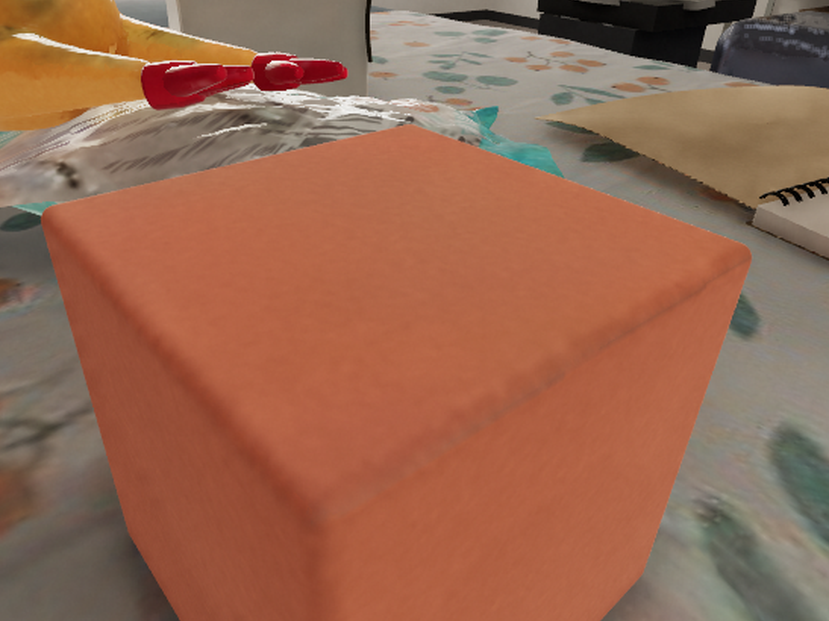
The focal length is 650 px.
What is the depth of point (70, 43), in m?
0.21
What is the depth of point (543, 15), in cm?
79.6
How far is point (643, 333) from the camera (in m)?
0.07
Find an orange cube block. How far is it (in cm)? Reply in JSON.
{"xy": [406, 468], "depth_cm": 5.2}
